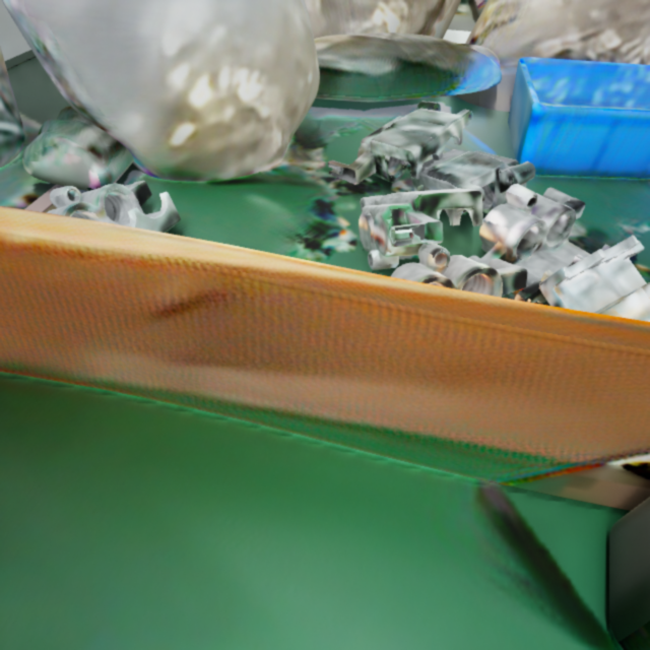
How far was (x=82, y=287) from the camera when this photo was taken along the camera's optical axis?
0.730ft

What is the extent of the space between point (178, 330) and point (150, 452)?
0.220 feet

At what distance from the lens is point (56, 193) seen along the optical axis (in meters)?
0.359

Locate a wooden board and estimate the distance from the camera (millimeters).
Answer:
[350,371], 213 millimeters

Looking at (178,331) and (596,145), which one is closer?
(178,331)

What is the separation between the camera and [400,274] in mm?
309

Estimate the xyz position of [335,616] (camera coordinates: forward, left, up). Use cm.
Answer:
(20.1, -0.4, -11.0)

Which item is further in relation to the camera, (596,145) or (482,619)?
(596,145)

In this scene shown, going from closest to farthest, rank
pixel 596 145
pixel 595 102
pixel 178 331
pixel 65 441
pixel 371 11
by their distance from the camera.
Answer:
pixel 178 331, pixel 65 441, pixel 596 145, pixel 595 102, pixel 371 11

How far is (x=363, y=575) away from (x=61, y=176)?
1.167ft

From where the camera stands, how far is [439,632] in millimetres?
198

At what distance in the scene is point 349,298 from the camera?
0.187 m

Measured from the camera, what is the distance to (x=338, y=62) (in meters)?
0.534

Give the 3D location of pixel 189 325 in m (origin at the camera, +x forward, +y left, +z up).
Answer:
(0.222, 0.057, 0.000)

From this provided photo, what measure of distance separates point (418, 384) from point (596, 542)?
4.19 inches

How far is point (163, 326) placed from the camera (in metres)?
0.227

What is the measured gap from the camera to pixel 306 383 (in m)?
0.227

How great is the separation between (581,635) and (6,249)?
27.0cm
